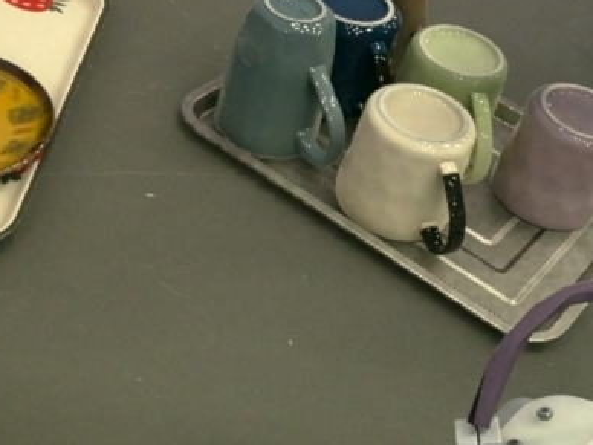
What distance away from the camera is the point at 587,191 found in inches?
32.38

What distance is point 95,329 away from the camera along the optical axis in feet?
2.22

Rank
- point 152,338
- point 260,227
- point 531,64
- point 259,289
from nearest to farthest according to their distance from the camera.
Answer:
1. point 152,338
2. point 259,289
3. point 260,227
4. point 531,64

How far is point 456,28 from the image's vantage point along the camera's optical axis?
2.855ft

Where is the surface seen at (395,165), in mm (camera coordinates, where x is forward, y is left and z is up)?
(755, -69, 40)

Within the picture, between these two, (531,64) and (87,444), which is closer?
(87,444)

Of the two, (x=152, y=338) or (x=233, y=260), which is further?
(x=233, y=260)

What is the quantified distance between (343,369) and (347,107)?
0.27m

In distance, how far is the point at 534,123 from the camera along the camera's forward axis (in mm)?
811

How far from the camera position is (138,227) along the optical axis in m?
0.75

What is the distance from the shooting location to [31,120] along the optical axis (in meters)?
0.79

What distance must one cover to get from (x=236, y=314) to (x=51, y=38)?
31.7 centimetres

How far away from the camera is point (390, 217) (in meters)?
0.78

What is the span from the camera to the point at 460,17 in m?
1.07

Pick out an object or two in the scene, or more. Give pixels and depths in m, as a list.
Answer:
- cream mug (395,133): 0.748 m
- purple mug (569,162): 0.804 m
- tall grey blue mug (255,94): 0.803 m

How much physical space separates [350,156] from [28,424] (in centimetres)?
30.9

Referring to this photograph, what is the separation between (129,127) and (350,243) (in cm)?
19.6

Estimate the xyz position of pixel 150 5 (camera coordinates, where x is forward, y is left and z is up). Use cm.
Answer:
(96.6, 13.0, 19.4)
